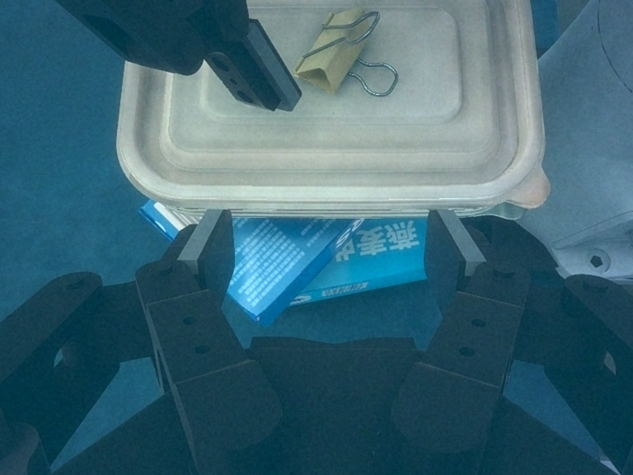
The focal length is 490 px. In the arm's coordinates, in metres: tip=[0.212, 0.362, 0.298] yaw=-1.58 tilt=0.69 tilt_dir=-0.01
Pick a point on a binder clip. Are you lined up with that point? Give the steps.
Binder clip: at (339, 31)
Where the gripper would land if lowered straight down: (325, 308)
Offset right in the image ≈ 0.004 m
Offset up in the image ≈ 0.088 m
Image right, in the arm's axes = (cos(yaw), sin(yaw)) = (cos(-1.58), sin(-1.58)) = (-0.009, -1.000)
Image up, in the arm's axes = (-sin(yaw), cos(yaw)) = (1.000, -0.009)
Move = offset right × image right + offset up × image up = 0.004 × (-0.009, -1.000) + 0.088 × (1.000, -0.009) = (0.088, -0.005) m
New position = tip + move = (0.212, 0.362) + (0.088, -0.005) = (0.300, 0.357) m
Length of the move = √(0.088² + (-0.005)²) = 0.088 m
Lined up (within 0.02 m)? 0.088 ≥ 0.02, so no
